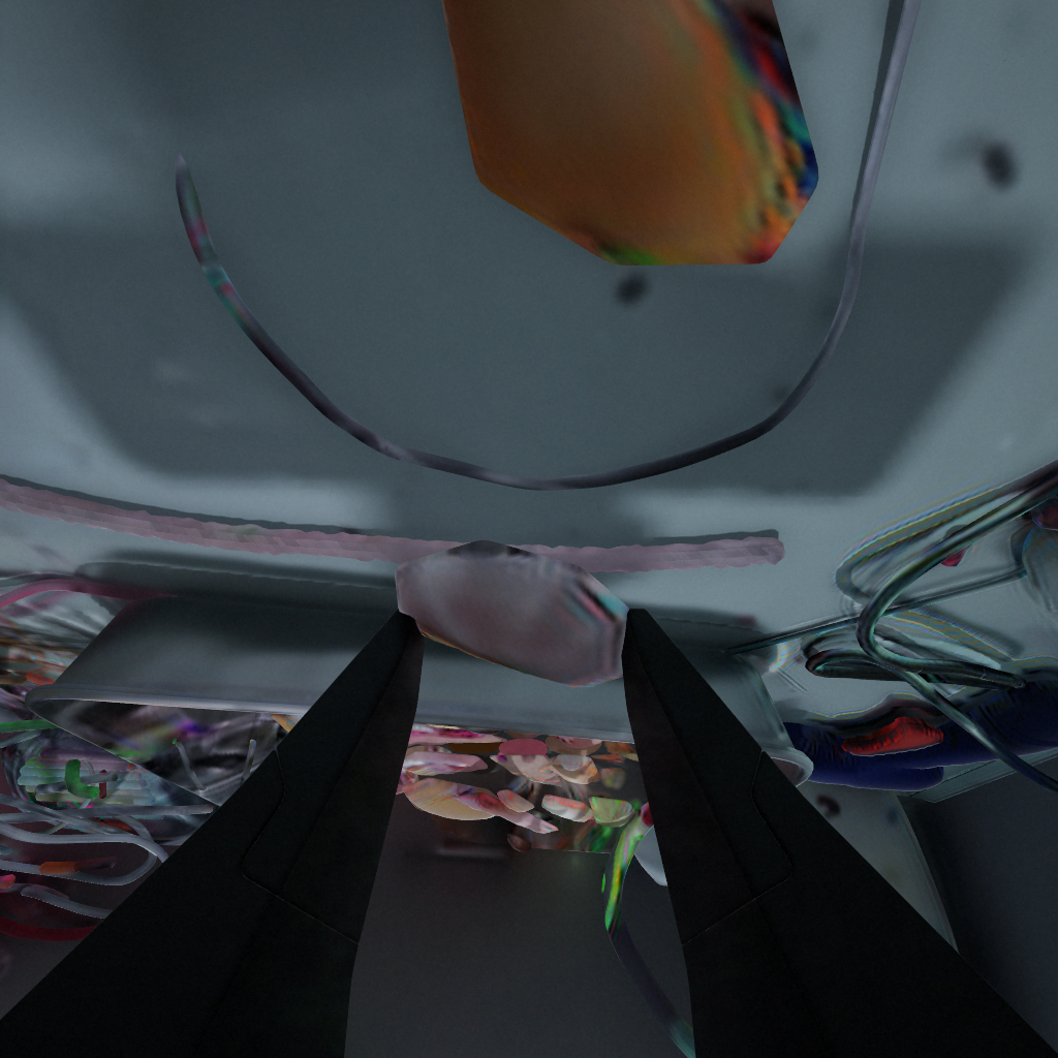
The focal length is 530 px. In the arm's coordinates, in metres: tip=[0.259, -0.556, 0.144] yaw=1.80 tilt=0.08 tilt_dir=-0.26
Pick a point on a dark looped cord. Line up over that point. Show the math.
Dark looped cord: pixel (1007, 512)
Going straight down, the gripper lands at: (535, 459)
Gap right in the image ~ 0.120 m
Gap up in the image ~ -0.008 m
Image right, in the arm's axes = (cos(yaw), sin(yaw)) = (cos(1.80), sin(1.80)) = (-0.227, 0.974)
Image up, in the arm's axes = (-sin(yaw), cos(yaw)) = (-0.974, -0.227)
Move = gap right * image right + gap up * image up = 0.120 * (-0.227, 0.974) + (-0.008) * (-0.974, -0.227) = (-0.019, 0.119) m
Target = tip + move = (0.259, -0.556) + (-0.019, 0.119) = (0.240, -0.437) m
Length of the move = sqrt((-0.019)**2 + 0.119**2) = 0.121 m
Lined up already (within 0.02 m)? 0.121 >= 0.02, so no
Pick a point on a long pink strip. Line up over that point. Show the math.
Long pink strip: pixel (139, 520)
Going straight down, the gripper lands at: (535, 459)
Gap right in the image ~ -0.113 m
Gap up in the image ~ -0.023 m
Image right, in the arm's axes = (cos(yaw), sin(yaw)) = (cos(1.80), sin(1.80)) = (-0.227, 0.974)
Image up, in the arm's axes = (-sin(yaw), cos(yaw)) = (-0.974, -0.227)
Move = gap right * image right + gap up * image up = -0.113 * (-0.227, 0.974) + (-0.023) * (-0.974, -0.227) = (0.048, -0.105) m
Target = tip + move = (0.259, -0.556) + (0.048, -0.105) = (0.307, -0.661) m
Length of the move = sqrt(0.048**2 + (-0.105)**2) = 0.115 m
Lined up already (within 0.02 m)? 0.115 >= 0.02, so no
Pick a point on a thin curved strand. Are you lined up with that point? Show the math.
Thin curved strand: pixel (899, 61)
Going straight down, the gripper lands at: (535, 459)
Gap right in the image ~ 0.049 m
Gap up in the image ~ 0.079 m
Image right, in the arm's axes = (cos(yaw), sin(yaw)) = (cos(1.80), sin(1.80)) = (-0.227, 0.974)
Image up, in the arm's axes = (-sin(yaw), cos(yaw)) = (-0.974, -0.227)
Move = gap right * image right + gap up * image up = 0.049 * (-0.227, 0.974) + 0.079 * (-0.974, -0.227) = (-0.088, 0.030) m
Target = tip + move = (0.259, -0.556) + (-0.088, 0.030) = (0.171, -0.526) m
Length of the move = sqrt((-0.088)**2 + 0.030**2) = 0.093 m
Lined up (within 0.02 m)? 0.093 >= 0.02, so no
